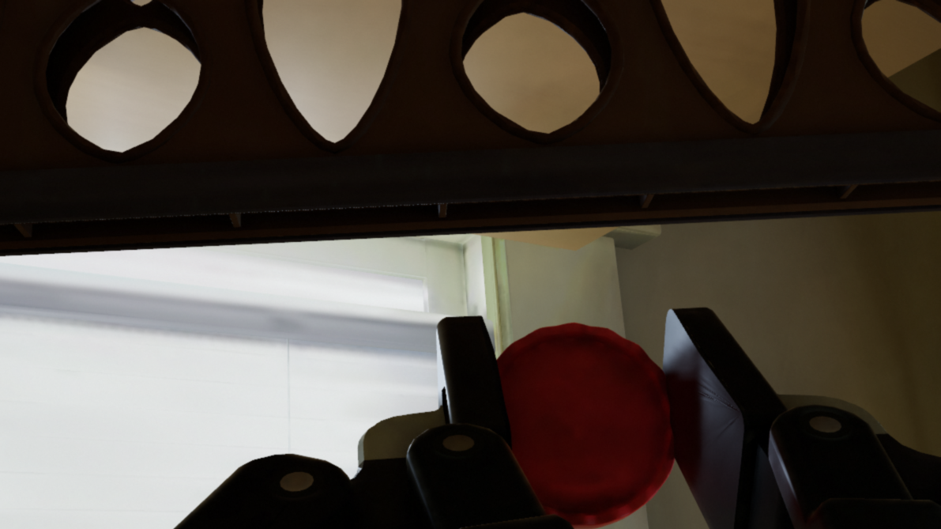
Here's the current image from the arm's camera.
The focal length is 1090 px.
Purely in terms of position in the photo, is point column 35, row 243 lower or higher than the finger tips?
Higher

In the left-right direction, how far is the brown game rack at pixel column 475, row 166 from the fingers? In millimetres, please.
Left by 14 millimetres

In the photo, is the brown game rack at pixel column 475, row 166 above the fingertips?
Yes

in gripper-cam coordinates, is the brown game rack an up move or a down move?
Up

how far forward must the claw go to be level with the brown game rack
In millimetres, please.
19 millimetres

